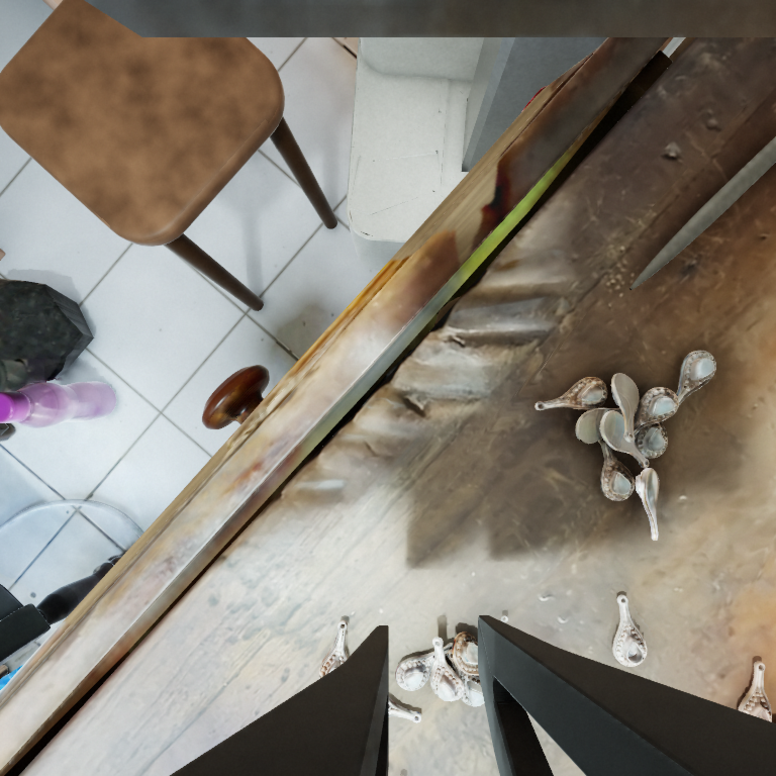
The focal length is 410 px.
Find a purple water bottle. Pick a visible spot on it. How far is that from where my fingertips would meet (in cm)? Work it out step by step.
Where the fingertips would meet: at (432, 646), depth: about 10.3 cm
Purple water bottle: at (72, 400), depth: about 80.8 cm
Ahead = object depth - fingertip depth = 80.8 - 10.3 = 70.5 cm
Right of the fingertips: about -63.7 cm
Down from the fingertips: about -4.1 cm
Straight-line distance = sqrt(ahead^2 + right^2 + down^2) = sqrt(70.5^2 + (-63.7)^2 + (-4.1)^2) = 95.1 cm
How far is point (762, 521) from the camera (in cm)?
13.2
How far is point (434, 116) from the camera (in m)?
0.68
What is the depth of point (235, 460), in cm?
17.8
